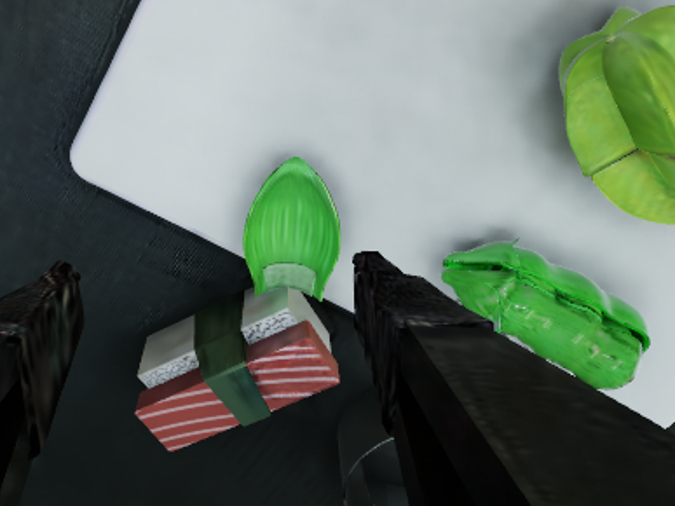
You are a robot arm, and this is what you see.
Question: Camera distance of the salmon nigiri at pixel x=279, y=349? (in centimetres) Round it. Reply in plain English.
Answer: It's roughly 24 centimeters from the lens.

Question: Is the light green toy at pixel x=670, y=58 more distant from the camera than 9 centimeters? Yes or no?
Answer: Yes.

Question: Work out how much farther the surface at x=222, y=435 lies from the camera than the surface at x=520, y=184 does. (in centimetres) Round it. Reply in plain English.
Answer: It's 7 centimeters farther away.

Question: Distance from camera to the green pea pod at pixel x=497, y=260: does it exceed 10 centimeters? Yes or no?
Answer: Yes.

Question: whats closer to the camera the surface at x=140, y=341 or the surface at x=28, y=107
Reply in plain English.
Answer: the surface at x=28, y=107

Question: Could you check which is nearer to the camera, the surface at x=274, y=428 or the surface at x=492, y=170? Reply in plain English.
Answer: Closer: the surface at x=492, y=170

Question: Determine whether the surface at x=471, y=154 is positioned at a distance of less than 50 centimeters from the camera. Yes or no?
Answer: Yes.

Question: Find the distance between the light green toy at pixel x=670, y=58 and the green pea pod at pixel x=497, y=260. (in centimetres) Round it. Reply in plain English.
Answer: Straight line: 8 centimeters.

